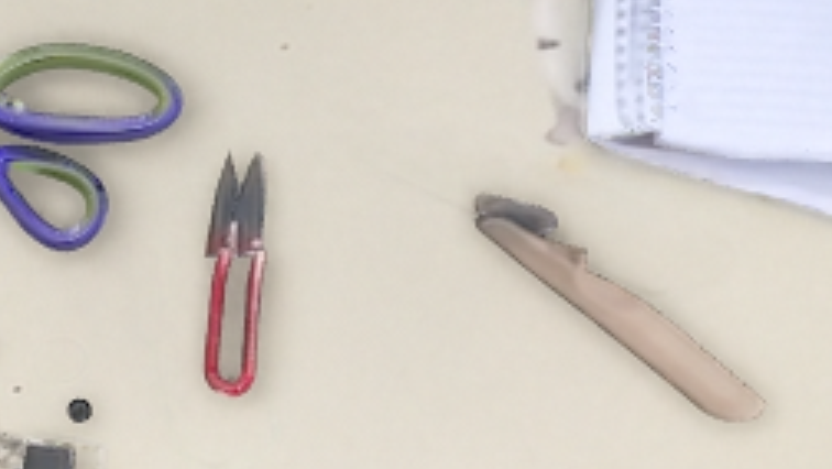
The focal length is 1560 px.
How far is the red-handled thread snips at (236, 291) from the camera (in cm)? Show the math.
Physical size ≈ 9.7 cm
Opposite edges: (236, 175), (236, 395)
Apparent size = 395 - 175 = 220 px
Depth = focal length * physical size / apparent size = 1560 * 9.7 / 220 = 68.8 cm
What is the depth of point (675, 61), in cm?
69.3
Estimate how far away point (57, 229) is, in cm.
66.9
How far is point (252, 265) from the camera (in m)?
0.679
